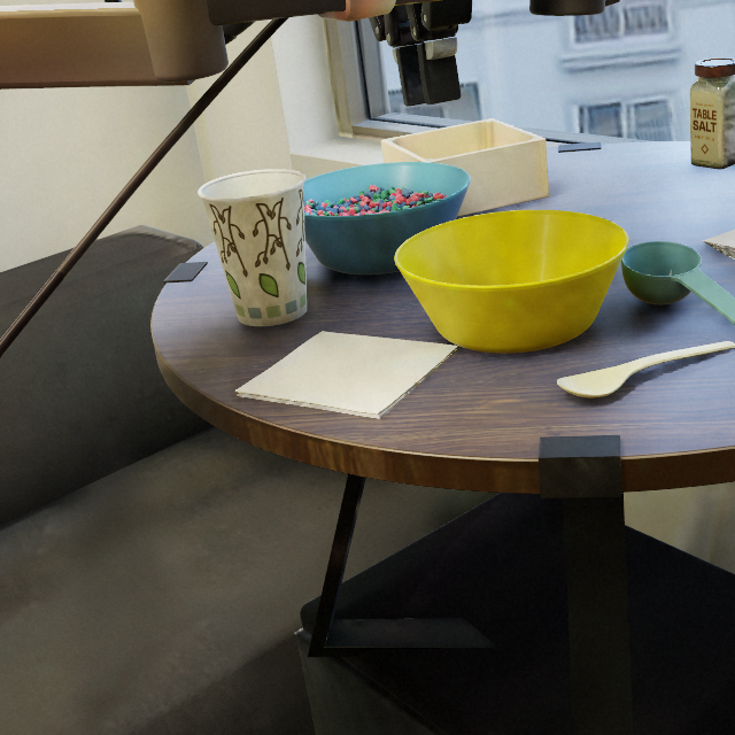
From the camera's viewpoint, is the paper cup seen at [270, 252] closer in than the beige spoon seen at [589, 388]?
[A] Yes
[B] No
[B] No
Need depth of the yellow bowl seen at [539, 288] from the camera.
[A] 0.230m
[B] 1.569m
[C] 0.436m
[D] 0.827m
[D] 0.827m
nearer the camera? the surface at [620, 600] or the surface at [241, 657]
[A] the surface at [241, 657]
[B] the surface at [620, 600]
[B] the surface at [620, 600]
What distance is the white napkin seen at [349, 380] from the camera at?
[A] 2.301m
[B] 0.864m
[C] 1.410m
[D] 3.754m
[B] 0.864m
Find out if the surface at [230, 636] is farther than 3.2m from the camera
[A] Yes
[B] No
[B] No
Give me the range from the camera to the surface at [48, 543].
[A] 3.534m
[B] 1.093m
[C] 0.608m
[D] 1.966m
[D] 1.966m
distance camera the surface at [234, 527]
[A] 1.932m
[B] 7.174m
[C] 1.002m
[D] 3.722m
[A] 1.932m
